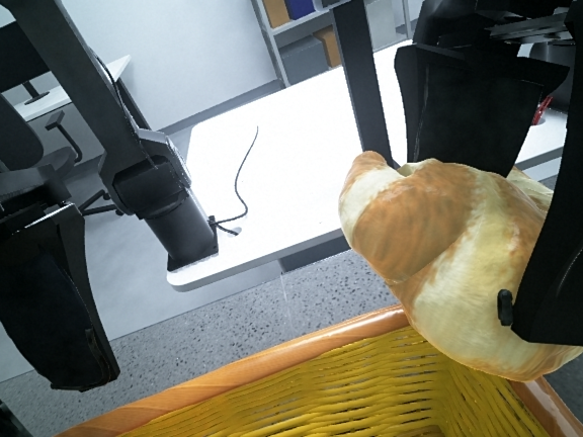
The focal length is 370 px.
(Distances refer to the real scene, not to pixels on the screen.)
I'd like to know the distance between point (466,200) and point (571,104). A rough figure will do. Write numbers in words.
three centimetres
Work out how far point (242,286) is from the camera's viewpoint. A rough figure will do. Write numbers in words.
one hundred fifty-six centimetres
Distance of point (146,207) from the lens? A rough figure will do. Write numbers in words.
forty-seven centimetres
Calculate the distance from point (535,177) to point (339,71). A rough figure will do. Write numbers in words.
ninety-eight centimetres
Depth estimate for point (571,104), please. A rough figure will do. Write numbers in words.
seven centimetres
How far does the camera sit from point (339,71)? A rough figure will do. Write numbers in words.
one hundred five centimetres
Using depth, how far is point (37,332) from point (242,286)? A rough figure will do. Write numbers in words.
one hundred forty-three centimetres
